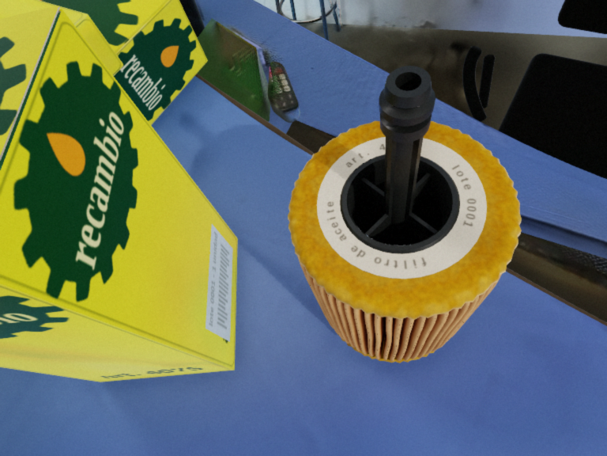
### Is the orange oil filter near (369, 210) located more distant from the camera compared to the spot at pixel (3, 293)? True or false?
True.

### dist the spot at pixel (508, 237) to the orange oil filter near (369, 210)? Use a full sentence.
The real-world distance between the spot at pixel (508, 237) and the orange oil filter near (369, 210) is approximately 41 mm.

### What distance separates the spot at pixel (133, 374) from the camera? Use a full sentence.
The z-distance from the camera to the spot at pixel (133, 374) is 181 mm.

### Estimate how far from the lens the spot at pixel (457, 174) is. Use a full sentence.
The spot at pixel (457, 174) sits 109 mm from the camera.

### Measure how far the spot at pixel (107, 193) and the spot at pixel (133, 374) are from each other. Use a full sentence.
The distance separating the spot at pixel (107, 193) and the spot at pixel (133, 374) is roughly 112 mm.

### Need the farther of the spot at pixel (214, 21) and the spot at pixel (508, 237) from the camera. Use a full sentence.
Measured from the camera, the farther of the spot at pixel (214, 21) and the spot at pixel (508, 237) is the spot at pixel (214, 21).

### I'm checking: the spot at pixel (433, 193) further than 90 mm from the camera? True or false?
True.

